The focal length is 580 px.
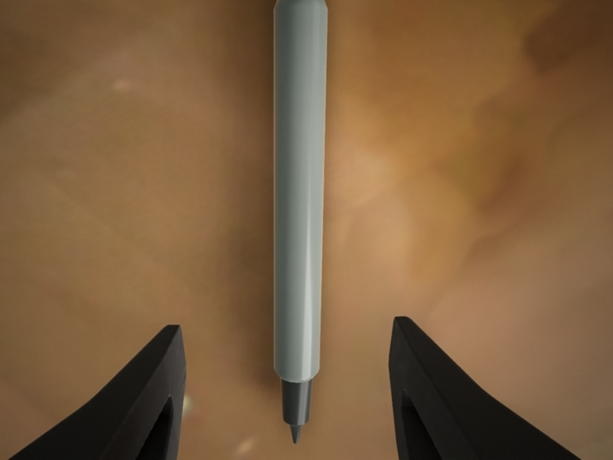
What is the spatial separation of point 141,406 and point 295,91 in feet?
0.279

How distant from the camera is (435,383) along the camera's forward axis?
91 millimetres

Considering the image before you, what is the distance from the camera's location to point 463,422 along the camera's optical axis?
8.0 cm

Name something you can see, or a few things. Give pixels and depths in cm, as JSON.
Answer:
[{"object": "grey pen", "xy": [305, 168], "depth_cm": 14.9}]

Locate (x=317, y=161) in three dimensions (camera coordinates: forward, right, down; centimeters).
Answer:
(15.1, 0.3, -1.8)

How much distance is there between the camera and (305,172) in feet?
0.490

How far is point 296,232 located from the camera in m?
0.153

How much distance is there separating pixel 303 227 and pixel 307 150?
20mm

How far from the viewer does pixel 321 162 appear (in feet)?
0.499

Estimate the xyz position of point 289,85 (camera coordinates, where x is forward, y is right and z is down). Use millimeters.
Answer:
(145, -4, -36)

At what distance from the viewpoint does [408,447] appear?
4.27 inches

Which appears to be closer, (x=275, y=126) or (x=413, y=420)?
(x=413, y=420)

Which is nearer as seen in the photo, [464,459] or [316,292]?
[464,459]

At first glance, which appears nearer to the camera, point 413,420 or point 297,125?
point 413,420

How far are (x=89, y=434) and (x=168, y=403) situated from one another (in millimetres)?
34

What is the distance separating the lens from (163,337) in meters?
0.113

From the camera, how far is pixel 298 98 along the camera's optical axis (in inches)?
5.70
